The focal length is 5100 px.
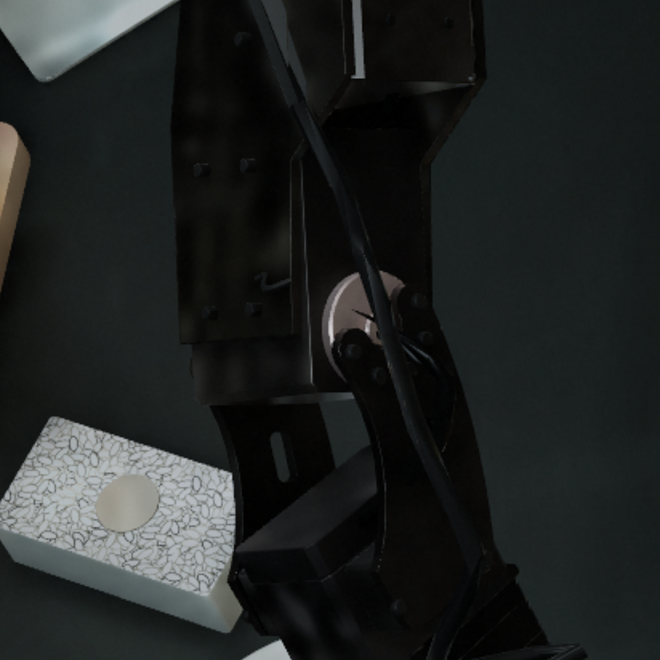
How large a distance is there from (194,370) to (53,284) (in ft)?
1.031

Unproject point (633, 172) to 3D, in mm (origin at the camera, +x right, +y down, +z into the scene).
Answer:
(84, -44, 1415)

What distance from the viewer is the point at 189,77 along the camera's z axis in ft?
3.728

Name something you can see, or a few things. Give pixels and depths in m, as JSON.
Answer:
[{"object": "small white box", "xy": [128, 529], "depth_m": 1.371}]

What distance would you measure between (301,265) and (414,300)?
0.088ft

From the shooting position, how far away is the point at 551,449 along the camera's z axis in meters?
1.373

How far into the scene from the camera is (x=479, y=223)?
4.660ft

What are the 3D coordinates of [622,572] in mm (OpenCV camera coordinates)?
(77, 64, 1346)

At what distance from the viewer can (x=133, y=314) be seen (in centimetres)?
143.6

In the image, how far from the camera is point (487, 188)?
1.426 meters

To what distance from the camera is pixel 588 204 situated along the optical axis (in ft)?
4.638

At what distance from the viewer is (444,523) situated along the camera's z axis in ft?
3.669

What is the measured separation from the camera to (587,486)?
1364mm
